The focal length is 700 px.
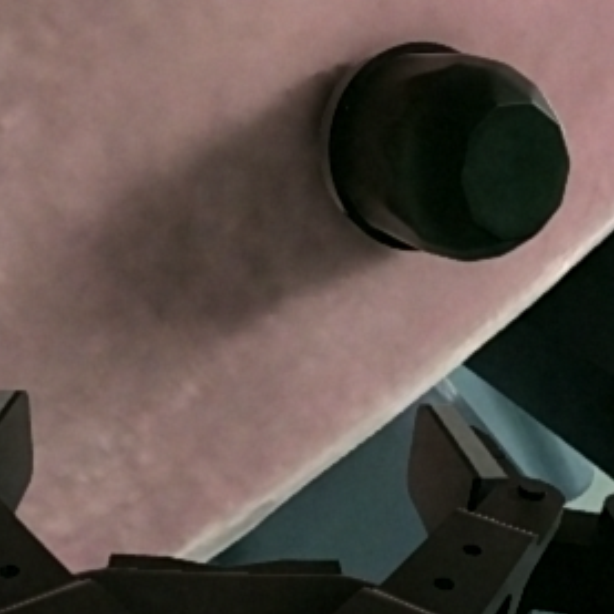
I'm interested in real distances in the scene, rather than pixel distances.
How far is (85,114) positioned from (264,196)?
75 millimetres

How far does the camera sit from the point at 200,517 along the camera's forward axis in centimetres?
29.9

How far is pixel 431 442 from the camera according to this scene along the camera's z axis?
14.0 centimetres

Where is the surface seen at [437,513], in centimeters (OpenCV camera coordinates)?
(2.6, 4.0, 13.1)

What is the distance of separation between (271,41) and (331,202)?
0.224 ft

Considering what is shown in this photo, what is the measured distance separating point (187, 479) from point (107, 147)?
0.478ft

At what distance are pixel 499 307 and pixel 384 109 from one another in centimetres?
13.3

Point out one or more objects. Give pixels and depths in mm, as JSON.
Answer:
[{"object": "black dice shaker", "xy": [466, 151], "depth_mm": 206}]

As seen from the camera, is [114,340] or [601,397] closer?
[114,340]

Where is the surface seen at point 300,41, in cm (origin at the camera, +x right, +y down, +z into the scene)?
(0.0, -10.1, 25.1)

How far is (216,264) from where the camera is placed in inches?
10.47

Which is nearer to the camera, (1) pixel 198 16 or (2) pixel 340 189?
(1) pixel 198 16

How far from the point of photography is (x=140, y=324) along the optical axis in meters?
0.26

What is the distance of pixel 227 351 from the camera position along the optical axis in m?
0.28

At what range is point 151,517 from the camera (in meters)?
0.29

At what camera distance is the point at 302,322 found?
0.947ft

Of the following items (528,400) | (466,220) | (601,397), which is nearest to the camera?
(466,220)

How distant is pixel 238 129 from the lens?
25.3cm
